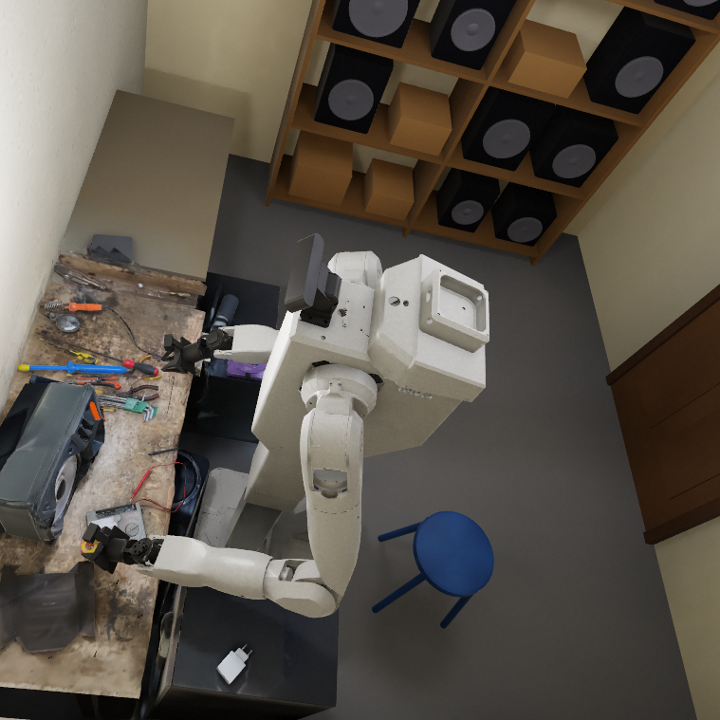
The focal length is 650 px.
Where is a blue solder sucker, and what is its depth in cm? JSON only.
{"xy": [78, 367], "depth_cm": 206.7}
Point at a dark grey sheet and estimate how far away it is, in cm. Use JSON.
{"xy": [61, 618], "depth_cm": 169.2}
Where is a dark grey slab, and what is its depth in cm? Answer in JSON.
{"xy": [102, 249], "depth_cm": 232.1}
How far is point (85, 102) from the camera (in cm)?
229.7
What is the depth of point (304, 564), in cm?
148.8
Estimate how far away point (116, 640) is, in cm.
169.7
